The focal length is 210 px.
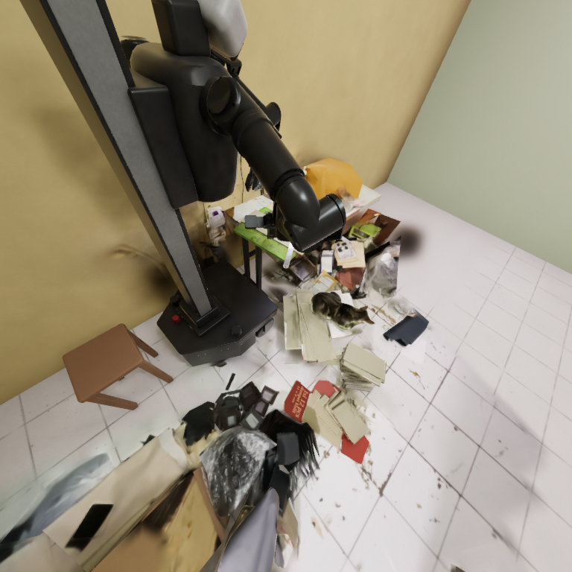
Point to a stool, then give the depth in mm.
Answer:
(114, 354), 961 mm

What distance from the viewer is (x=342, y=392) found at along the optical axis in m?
1.320

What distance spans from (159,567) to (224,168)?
1309mm

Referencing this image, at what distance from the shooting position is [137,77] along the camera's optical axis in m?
0.473

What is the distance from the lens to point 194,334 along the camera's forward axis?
46.65 inches

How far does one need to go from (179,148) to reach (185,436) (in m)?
1.360

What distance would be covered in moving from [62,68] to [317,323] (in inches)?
52.40

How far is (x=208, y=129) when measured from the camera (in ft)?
1.690

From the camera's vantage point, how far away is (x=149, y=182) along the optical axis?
21.95 inches

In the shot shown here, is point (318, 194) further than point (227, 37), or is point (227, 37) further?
point (318, 194)

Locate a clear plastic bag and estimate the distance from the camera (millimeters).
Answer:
(234,474), 923 millimeters

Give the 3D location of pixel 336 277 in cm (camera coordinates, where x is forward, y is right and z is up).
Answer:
(165.9, 40.3, 6.9)

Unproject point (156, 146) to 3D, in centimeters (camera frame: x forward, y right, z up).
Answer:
(50.8, -31.8, 34.3)

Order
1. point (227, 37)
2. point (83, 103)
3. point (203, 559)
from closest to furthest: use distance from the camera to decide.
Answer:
point (83, 103) < point (227, 37) < point (203, 559)

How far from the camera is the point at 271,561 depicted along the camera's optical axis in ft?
2.376

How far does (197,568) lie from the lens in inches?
27.40

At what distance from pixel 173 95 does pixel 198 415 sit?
141.6 cm

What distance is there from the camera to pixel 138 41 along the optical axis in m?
0.568

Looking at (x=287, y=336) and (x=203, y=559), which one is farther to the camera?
(x=287, y=336)

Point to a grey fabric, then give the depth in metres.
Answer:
[255, 533], 0.745 metres
